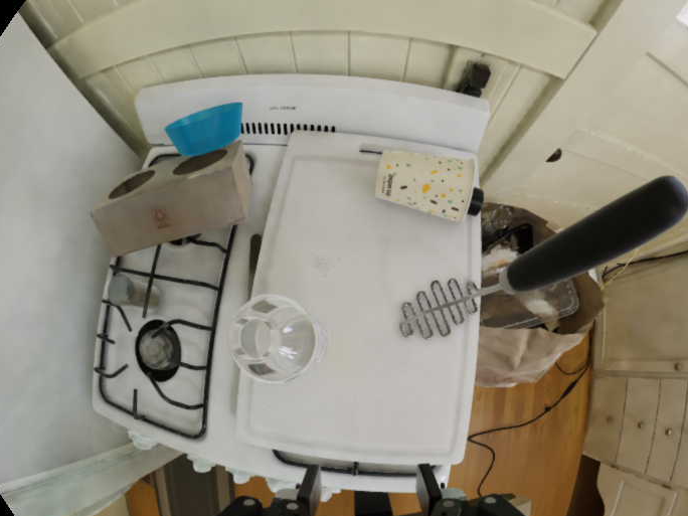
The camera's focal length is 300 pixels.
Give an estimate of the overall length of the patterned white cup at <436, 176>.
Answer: It measures roughly 11.1 cm.
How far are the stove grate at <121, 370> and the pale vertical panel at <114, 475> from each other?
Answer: Looks like 32.1 cm.
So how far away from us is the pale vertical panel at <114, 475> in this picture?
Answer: The camera is 34.6 cm from the pale vertical panel at <114, 475>.
